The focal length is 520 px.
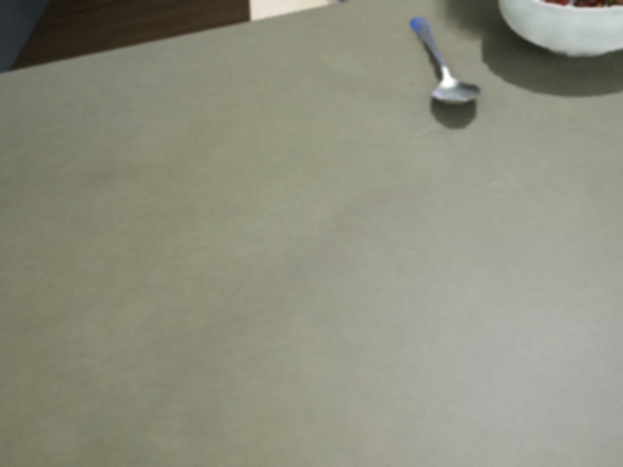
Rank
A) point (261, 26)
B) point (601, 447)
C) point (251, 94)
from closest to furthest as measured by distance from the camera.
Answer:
1. point (601, 447)
2. point (251, 94)
3. point (261, 26)

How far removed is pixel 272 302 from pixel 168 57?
40.0 centimetres

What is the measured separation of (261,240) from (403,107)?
0.632 ft

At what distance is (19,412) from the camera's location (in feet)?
1.136

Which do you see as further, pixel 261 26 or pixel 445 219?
pixel 261 26

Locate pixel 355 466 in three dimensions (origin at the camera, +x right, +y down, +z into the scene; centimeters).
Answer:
(2.4, 12.7, 28.4)

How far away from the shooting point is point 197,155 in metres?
0.494

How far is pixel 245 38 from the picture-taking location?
0.630 meters

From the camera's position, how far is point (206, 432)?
12.31 inches

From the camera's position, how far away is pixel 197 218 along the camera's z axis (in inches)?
17.22

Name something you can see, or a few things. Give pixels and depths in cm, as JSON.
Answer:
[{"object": "silver spoon", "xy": [466, 91], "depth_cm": 47.5}, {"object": "white bowl", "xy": [606, 35], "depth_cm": 42.3}]

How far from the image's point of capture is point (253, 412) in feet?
1.035

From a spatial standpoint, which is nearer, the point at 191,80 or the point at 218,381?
the point at 218,381

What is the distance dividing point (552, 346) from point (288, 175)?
24.9cm

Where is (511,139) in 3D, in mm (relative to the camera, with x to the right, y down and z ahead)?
(168, -79, 431)

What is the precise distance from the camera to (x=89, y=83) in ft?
2.049

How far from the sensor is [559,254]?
34.8 cm

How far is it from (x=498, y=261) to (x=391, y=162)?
0.431 feet
